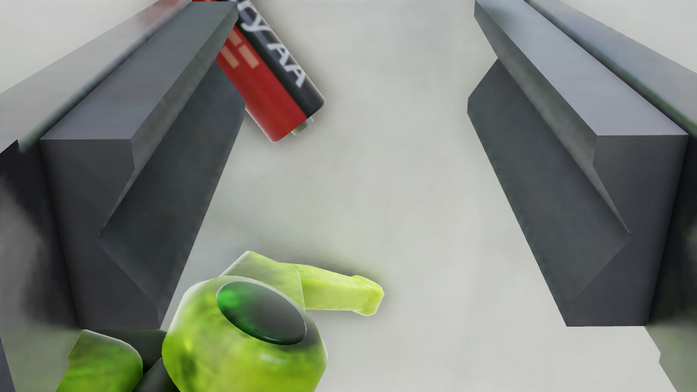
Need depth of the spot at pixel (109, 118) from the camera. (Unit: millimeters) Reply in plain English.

Close to 61 mm.

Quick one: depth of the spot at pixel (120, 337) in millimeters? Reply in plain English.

Roughly 108 mm.

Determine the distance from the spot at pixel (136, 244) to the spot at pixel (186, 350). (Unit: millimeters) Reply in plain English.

approx 32 mm

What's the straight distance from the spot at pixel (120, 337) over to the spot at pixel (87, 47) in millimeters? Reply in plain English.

48 mm

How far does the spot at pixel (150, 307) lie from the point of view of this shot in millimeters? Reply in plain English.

The camera is 64 mm from the spot at pixel (150, 307).

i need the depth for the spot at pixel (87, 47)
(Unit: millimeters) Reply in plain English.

It's 81 mm away.

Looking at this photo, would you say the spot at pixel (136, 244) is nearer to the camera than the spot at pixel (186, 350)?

yes

